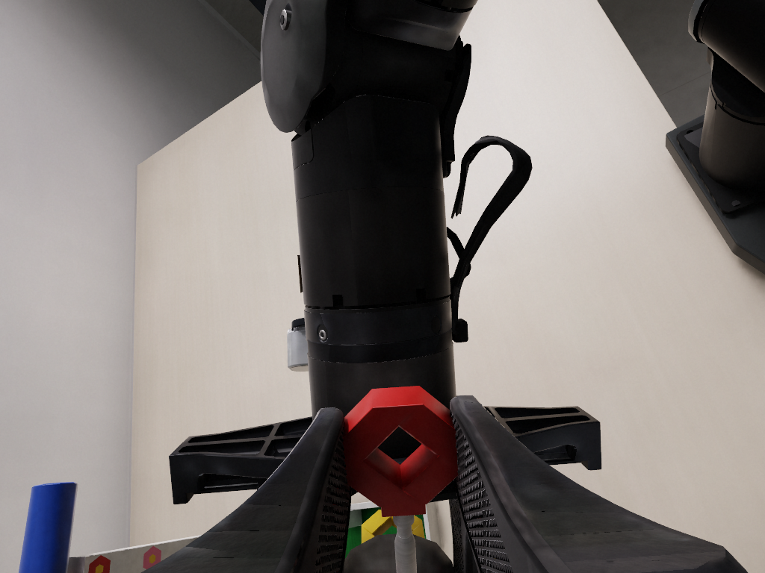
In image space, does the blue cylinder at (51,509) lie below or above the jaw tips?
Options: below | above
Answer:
below
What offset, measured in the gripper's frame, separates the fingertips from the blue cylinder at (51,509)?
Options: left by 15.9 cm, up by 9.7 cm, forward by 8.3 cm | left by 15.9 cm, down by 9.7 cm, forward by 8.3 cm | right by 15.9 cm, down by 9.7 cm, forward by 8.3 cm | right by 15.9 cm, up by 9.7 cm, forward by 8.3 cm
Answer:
left by 15.9 cm, down by 9.7 cm, forward by 8.3 cm
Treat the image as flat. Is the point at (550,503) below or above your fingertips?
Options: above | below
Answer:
below
